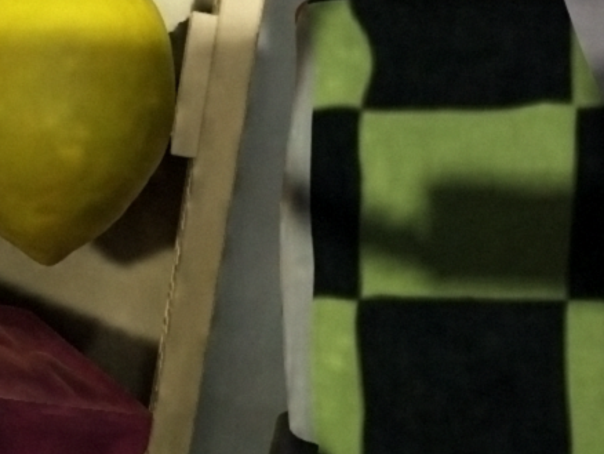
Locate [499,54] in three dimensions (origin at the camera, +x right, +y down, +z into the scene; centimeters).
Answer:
(2.3, -2.0, 13.7)

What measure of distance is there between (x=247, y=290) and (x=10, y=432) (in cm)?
8.5

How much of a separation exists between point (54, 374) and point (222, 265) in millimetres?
58

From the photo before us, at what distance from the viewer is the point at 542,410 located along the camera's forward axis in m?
0.139

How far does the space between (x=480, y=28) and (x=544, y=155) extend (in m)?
0.017

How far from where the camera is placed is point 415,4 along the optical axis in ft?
0.450

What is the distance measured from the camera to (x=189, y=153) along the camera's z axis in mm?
249

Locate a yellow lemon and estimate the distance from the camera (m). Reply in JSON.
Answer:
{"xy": [73, 94], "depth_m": 0.238}

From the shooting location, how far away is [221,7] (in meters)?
0.244

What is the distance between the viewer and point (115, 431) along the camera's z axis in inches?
10.24

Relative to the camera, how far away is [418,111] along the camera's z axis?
13.8 cm

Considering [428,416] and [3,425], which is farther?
[3,425]

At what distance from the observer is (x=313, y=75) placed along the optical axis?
0.140 metres

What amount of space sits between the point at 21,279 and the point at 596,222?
0.629 ft

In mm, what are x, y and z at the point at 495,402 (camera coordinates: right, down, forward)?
(23, 21, 140)

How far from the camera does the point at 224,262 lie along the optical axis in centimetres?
30.7

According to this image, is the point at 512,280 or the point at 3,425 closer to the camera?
the point at 512,280

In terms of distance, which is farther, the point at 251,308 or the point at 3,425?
the point at 251,308
